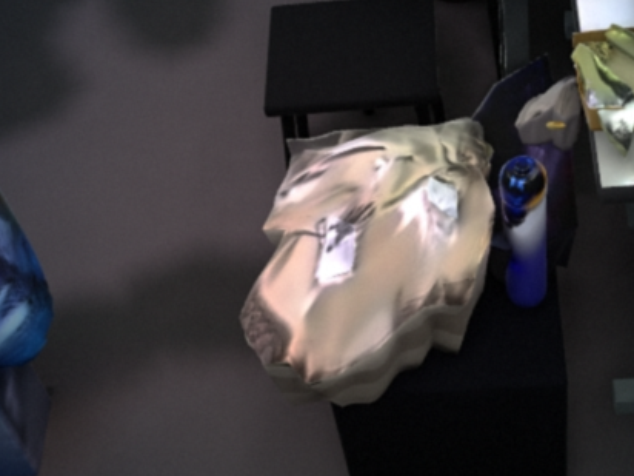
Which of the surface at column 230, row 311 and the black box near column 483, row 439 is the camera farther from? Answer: surface at column 230, row 311
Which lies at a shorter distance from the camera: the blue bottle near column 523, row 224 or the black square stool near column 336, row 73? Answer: blue bottle
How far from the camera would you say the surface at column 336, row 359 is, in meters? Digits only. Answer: 2.00
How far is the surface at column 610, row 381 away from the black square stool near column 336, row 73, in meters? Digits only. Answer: 0.80
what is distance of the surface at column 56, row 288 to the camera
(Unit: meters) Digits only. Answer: 2.89
